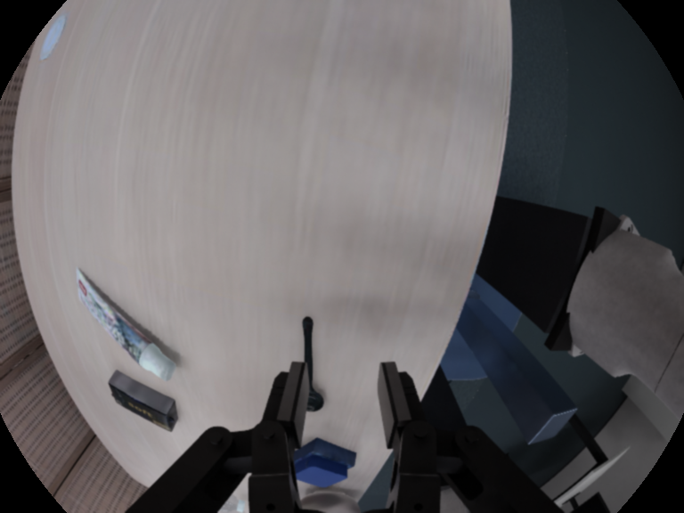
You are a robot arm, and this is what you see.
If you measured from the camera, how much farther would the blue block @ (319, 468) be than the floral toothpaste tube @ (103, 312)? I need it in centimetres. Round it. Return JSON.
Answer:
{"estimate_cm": 3}
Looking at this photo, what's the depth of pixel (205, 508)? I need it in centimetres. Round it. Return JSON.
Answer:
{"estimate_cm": 5}
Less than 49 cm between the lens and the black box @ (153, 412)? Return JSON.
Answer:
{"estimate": true}
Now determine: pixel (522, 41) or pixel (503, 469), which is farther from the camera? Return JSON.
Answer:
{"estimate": "pixel (522, 41)"}
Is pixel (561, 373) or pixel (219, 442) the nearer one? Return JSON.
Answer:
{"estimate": "pixel (219, 442)"}
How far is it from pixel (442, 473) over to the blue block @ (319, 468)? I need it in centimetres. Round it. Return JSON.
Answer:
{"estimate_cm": 24}
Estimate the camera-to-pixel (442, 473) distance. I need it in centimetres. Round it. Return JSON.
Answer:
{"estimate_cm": 7}
